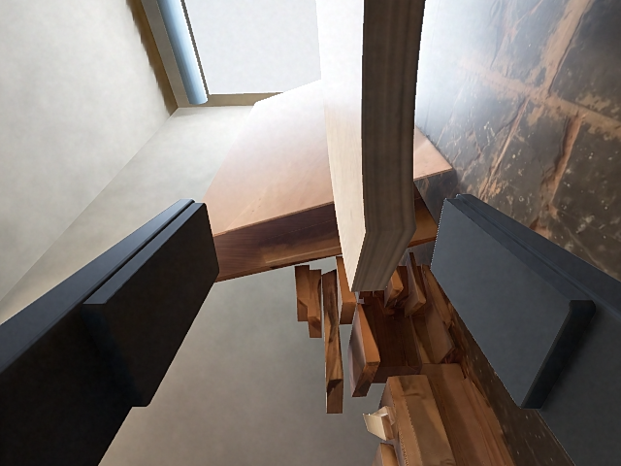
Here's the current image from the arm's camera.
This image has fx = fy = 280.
straight-line distance the cream curved wooden stool seen at (x=357, y=41) to the short plank seen at (x=362, y=349) (m) = 1.057
straight-line distance the spot at pixel (x=356, y=400) to the spot at pixel (x=304, y=179) (m) = 1.233
straight-line distance the spot at pixel (x=4, y=345) to the spot at pixel (x=455, y=251) (m) = 0.078
straight-line distance the spot at pixel (x=520, y=282) to the spot at pixel (x=301, y=444) (m) = 1.728
measured depth of the short plank seen at (x=362, y=349) (m) = 1.024
the spot at pixel (x=4, y=345) depth from viewpoint (m) = 0.031
the spot at pixel (x=356, y=400) z-depth (m) = 1.543
